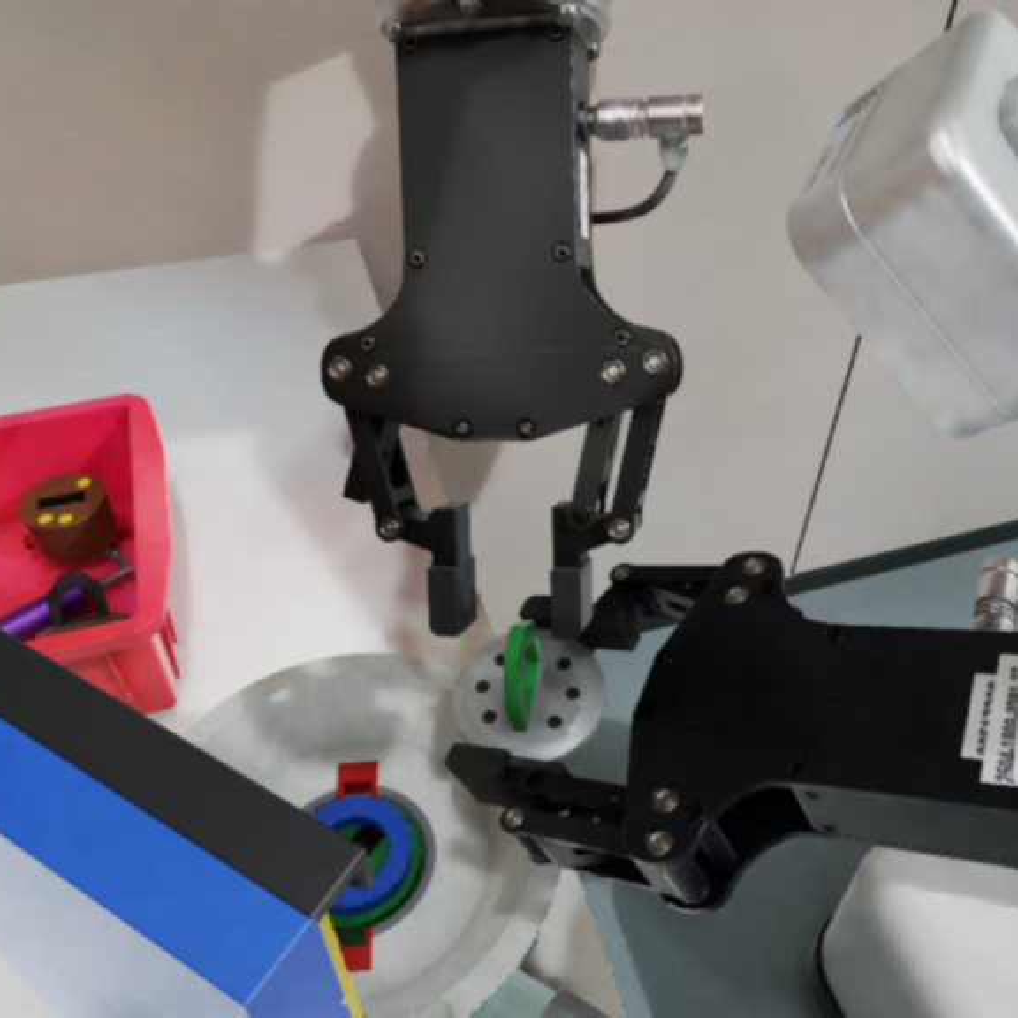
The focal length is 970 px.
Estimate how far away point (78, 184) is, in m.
0.726
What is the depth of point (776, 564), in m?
0.257
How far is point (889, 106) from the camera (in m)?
0.125
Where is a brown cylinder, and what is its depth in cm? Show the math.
Pixel: (57, 513)
Edge pixels: (27, 549), (105, 490)
Apparent size = √((105 - 27)² + (549 - 490)²) = 98 px
Real size ≈ 5.6 cm
Depth = focal length × real size / apparent size = 970 × 5.6 / 98 = 55.4 cm
